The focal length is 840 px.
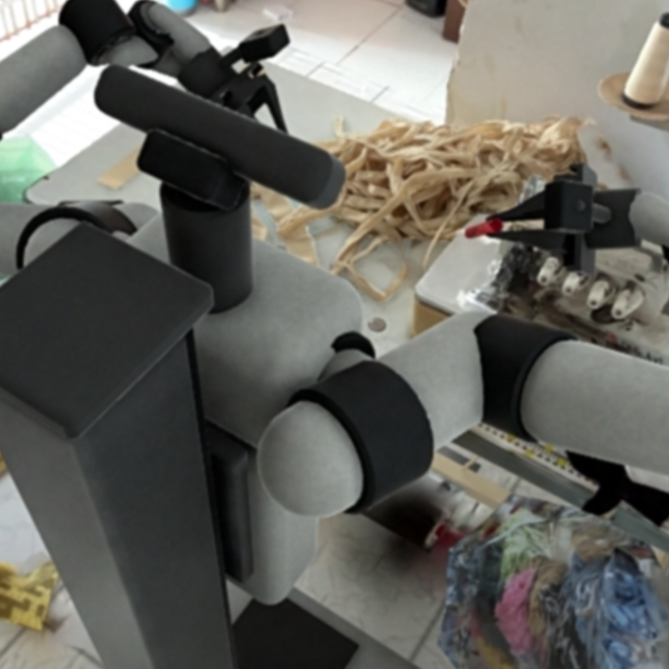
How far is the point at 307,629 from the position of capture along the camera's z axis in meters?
1.402

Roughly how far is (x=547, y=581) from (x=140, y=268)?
88.6cm

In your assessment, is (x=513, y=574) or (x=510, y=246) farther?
(x=513, y=574)

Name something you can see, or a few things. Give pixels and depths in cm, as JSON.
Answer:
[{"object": "cream thread cone", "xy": [648, 93], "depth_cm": 113.9}, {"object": "yellow checked cloth", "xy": [29, 586], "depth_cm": 159.8}, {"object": "black cloth strip", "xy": [607, 473], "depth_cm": 99.8}]

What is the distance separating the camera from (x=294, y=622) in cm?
141.0

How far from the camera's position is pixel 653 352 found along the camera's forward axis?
3.244ft

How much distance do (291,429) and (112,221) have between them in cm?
27.4

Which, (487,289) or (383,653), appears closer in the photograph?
(487,289)

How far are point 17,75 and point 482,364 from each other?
565 millimetres

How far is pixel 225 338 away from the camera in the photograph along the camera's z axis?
595 millimetres

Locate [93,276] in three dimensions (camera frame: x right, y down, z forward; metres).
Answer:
(-0.147, -0.035, 0.506)

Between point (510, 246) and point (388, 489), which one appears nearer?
point (388, 489)

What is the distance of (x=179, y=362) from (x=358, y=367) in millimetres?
136

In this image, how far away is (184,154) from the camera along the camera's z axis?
51.0cm

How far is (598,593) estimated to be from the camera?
1.041 meters

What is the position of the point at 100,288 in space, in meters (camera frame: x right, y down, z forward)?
(-0.141, -0.028, 0.500)

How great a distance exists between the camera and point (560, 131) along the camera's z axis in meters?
1.261

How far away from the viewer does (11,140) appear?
2.295 meters
